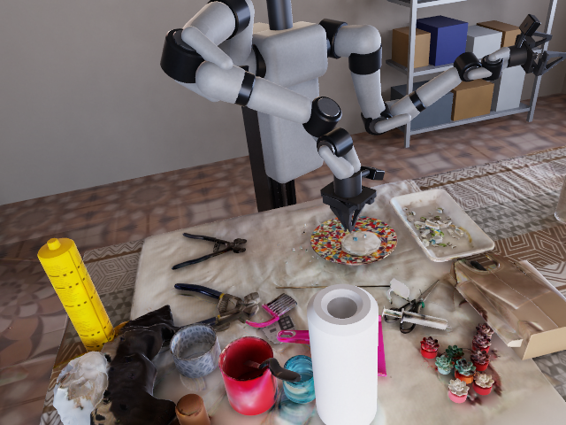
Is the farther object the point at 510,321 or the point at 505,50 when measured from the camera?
the point at 505,50

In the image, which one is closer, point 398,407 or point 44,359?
point 398,407

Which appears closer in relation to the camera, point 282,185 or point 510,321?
point 510,321

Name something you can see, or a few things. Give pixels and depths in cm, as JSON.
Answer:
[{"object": "black handled scissors", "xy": [427, 292], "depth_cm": 92.9}, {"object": "white cylinder", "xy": [354, 356], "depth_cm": 60.5}, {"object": "crumpled white bag", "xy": [85, 373], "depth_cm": 74.6}]

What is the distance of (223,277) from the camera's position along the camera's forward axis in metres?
1.04

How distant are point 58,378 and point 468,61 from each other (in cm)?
122.7

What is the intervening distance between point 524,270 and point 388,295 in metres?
0.27

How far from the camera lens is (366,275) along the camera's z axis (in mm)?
998

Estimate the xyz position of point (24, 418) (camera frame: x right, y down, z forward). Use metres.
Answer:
(-0.976, 0.775, 1.714)

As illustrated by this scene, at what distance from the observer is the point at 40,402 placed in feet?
5.79

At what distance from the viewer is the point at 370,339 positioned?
0.61 m

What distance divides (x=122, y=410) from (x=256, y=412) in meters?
0.21

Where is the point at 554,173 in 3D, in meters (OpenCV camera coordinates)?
(0.763, -0.110, 1.275)

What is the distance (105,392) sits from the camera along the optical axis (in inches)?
29.33

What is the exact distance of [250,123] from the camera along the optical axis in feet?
4.52

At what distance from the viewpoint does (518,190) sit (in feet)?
4.00

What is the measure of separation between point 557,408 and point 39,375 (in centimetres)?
188.8

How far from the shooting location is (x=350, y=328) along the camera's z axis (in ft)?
1.92
